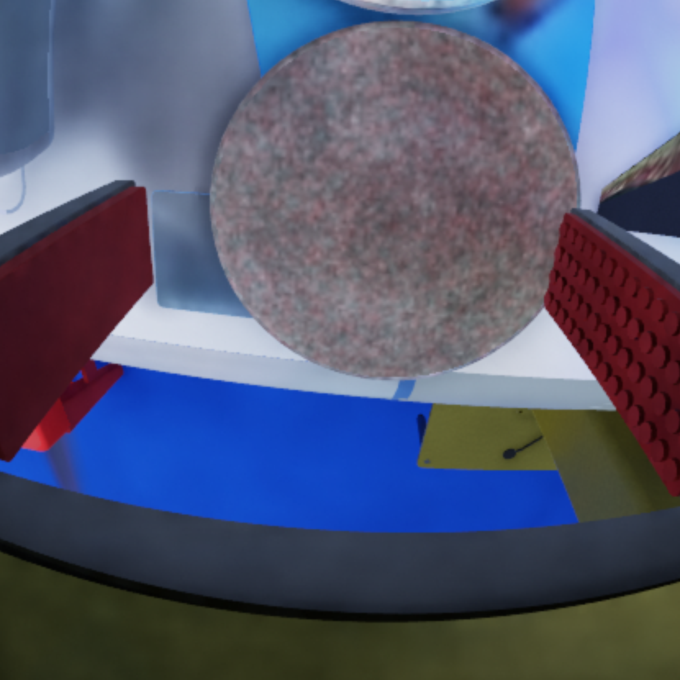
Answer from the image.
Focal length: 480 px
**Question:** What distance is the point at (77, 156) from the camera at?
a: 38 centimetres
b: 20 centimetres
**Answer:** b: 20 centimetres

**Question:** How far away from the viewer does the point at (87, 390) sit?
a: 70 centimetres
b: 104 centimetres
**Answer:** b: 104 centimetres

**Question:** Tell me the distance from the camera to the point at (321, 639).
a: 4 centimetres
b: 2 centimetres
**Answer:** b: 2 centimetres

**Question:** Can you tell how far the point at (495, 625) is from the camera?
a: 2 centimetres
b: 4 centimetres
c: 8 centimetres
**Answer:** a: 2 centimetres

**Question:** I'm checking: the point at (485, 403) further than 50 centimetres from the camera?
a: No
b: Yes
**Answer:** a: No

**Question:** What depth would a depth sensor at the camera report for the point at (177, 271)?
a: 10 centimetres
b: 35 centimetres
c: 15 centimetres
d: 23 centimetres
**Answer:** d: 23 centimetres

